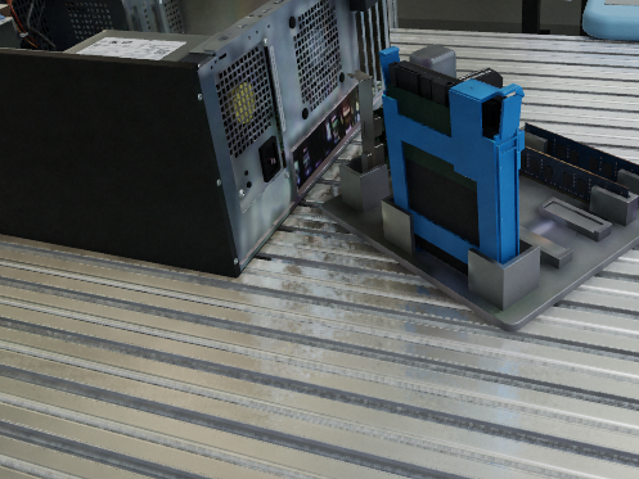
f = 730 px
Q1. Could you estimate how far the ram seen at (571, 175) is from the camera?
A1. 59.0 cm

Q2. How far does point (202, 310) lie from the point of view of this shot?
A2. 55.3 cm

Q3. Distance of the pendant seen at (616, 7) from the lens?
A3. 90.5 cm

